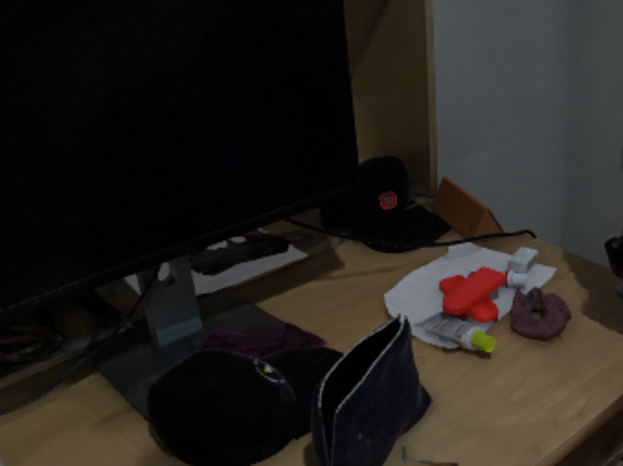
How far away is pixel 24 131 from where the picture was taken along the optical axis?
0.709 metres

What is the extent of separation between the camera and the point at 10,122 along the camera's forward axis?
2.286 ft

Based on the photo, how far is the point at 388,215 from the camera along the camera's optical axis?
1.241 m

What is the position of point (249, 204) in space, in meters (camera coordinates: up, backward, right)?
(0.035, -0.889, -0.076)

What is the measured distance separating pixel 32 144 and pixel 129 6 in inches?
6.96

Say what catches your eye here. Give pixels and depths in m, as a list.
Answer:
- navy blue pouch (355, 408): 0.665 m
- monitor (83, 138): 0.748 m
- brown box (465, 206): 1.201 m

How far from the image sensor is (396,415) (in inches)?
28.82

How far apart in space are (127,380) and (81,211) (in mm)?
251

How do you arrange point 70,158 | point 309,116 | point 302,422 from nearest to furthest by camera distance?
point 70,158
point 302,422
point 309,116

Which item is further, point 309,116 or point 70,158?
point 309,116

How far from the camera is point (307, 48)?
87.3cm

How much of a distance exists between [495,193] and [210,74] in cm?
117.5

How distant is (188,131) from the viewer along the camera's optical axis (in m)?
0.816

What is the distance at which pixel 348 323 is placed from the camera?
3.256 ft

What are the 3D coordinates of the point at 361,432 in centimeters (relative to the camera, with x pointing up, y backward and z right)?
(-19.2, -68.3, 4.7)

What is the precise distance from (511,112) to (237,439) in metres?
1.297

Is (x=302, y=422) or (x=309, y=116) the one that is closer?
(x=302, y=422)

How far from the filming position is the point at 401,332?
75.1 centimetres
